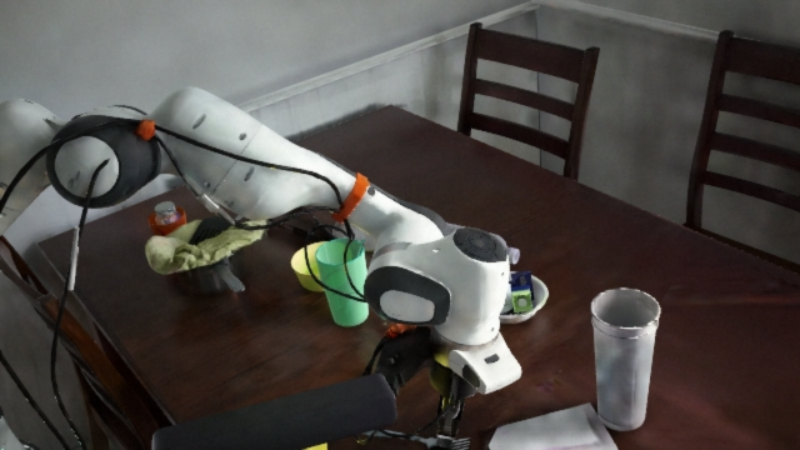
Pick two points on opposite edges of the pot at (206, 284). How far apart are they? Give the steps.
Real size ≈ 12.6 cm
Edges: (186, 290), (247, 267)
Size in pixels = sqrt((247 - 186)^2 + (290 - 267)^2) = 65 px
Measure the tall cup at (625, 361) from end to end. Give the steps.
Real size ≈ 20.9 cm
Edges: (625, 289), (625, 431)
Size in pixels = 431 - 289 = 142 px
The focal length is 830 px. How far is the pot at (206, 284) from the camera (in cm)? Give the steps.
Depth = focal length * real size / size in pixels = 830 * 12.6 / 65 = 160.9 cm
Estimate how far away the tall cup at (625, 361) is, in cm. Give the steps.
Depth = focal length * real size / size in pixels = 830 * 20.9 / 142 = 122.2 cm
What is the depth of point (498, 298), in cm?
102.7
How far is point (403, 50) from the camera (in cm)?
232.4
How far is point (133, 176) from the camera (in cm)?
92.2
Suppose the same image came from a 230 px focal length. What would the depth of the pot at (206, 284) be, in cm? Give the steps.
Depth = focal length * real size / size in pixels = 230 * 12.6 / 65 = 44.6 cm
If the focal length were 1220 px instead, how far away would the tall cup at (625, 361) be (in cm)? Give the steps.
Depth = focal length * real size / size in pixels = 1220 * 20.9 / 142 = 179.6 cm
